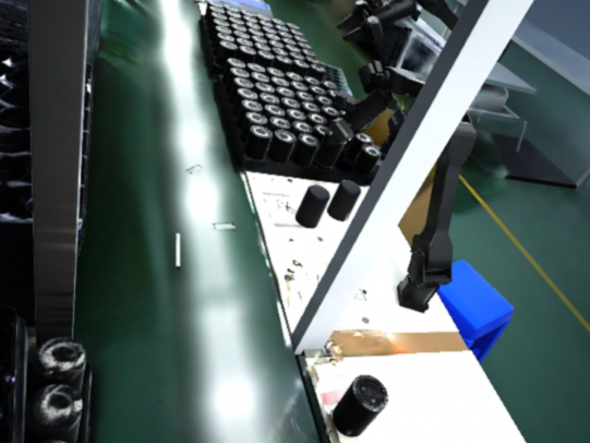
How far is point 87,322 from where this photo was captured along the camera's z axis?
0.790m

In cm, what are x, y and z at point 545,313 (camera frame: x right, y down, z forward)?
(133.9, 49.2, 251.1)

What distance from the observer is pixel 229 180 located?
122.5 cm

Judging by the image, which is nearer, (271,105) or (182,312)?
(182,312)

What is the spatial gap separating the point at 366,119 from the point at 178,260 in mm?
595

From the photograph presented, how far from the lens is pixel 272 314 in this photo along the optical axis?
0.932 metres

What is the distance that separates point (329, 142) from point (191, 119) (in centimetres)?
41.9

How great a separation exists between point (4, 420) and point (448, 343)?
32.44 inches

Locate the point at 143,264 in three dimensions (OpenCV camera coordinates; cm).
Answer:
(-29.0, 8.2, 92.1)

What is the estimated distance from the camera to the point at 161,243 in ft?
3.211

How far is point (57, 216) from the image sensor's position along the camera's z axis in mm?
545

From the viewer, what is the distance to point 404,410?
84.8cm

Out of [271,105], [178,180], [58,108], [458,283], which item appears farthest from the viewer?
[458,283]

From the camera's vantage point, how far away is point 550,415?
1962 millimetres

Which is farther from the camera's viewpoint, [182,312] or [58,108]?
[182,312]

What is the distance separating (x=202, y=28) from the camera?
1912mm

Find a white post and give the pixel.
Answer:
(452,100)

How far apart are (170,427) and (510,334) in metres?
2.012
